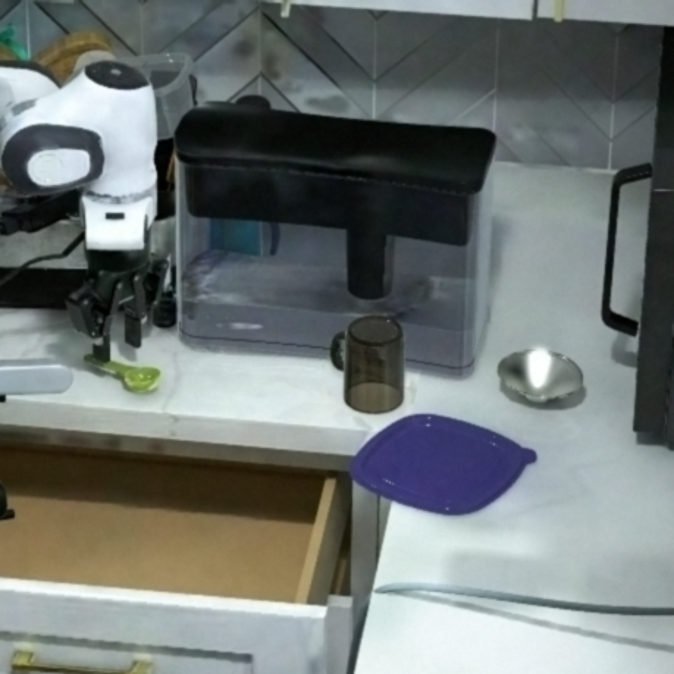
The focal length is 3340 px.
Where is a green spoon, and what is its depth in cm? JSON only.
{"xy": [137, 381], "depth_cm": 375.5}
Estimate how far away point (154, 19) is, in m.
4.198
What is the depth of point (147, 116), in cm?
359.6
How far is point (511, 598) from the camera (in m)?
3.370
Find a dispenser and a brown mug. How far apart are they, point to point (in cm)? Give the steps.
Dispenser: pixel (213, 122), depth ≈ 376.9 cm
Brown mug: pixel (363, 389), depth ≈ 371.2 cm
Gap in the image plane ≈ 34.3 cm
Depth gap = 376.9 - 371.2 = 5.7 cm
Total distance = √(gap in the image plane² + depth gap²) = √(34.3² + 5.7²) = 34.8 cm
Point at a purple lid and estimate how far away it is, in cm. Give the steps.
Location: (450, 460)
Opposite edges: (368, 441), (509, 488)
Size in pixels = √((509 - 368)² + (488 - 441)²) = 149 px
Physical size ≈ 17.0 cm
Depth = focal length × physical size / size in pixels = 3340 × 17.0 / 149 = 381.1 cm
